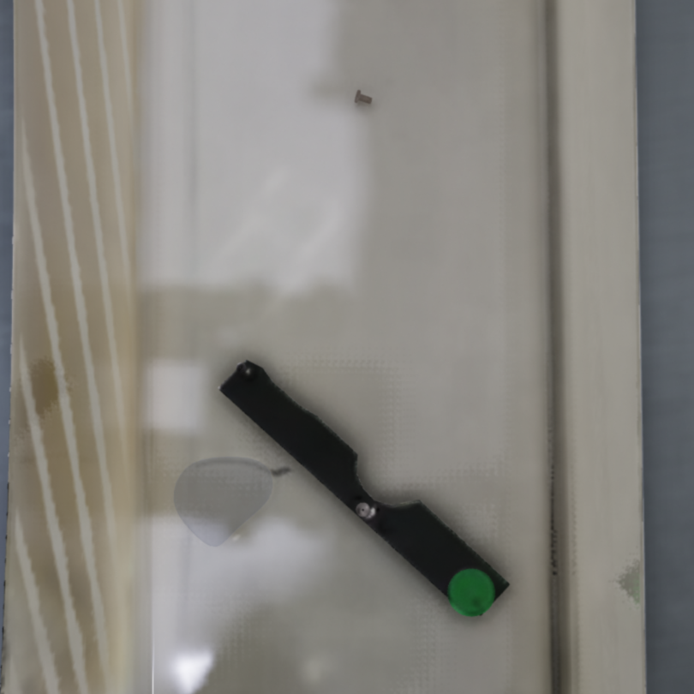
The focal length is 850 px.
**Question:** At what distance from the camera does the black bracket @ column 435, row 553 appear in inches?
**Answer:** 6.1

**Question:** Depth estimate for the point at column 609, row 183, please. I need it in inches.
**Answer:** 5.0

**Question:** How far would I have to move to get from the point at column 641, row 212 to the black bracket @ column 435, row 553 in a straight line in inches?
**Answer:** 3.0

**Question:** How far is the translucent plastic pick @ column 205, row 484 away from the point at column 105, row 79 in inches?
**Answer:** 2.9

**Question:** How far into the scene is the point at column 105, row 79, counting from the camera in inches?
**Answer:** 5.6

